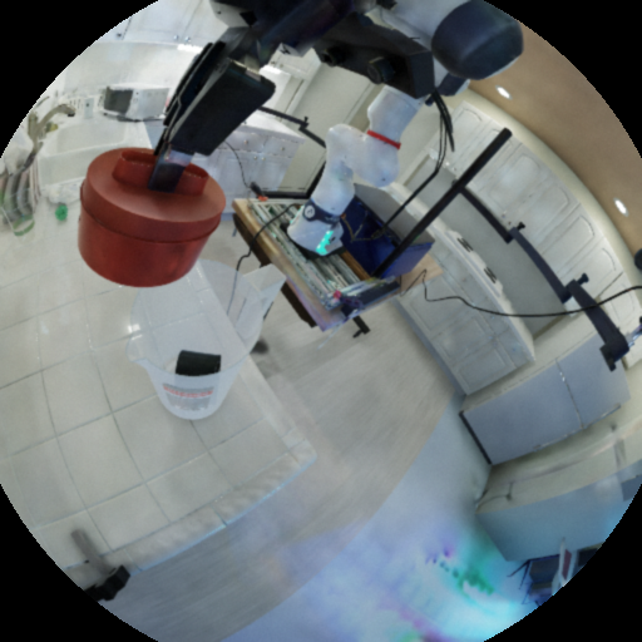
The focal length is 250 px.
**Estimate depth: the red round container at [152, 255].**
0.130 m

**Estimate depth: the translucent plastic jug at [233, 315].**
0.295 m

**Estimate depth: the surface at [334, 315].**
0.735 m

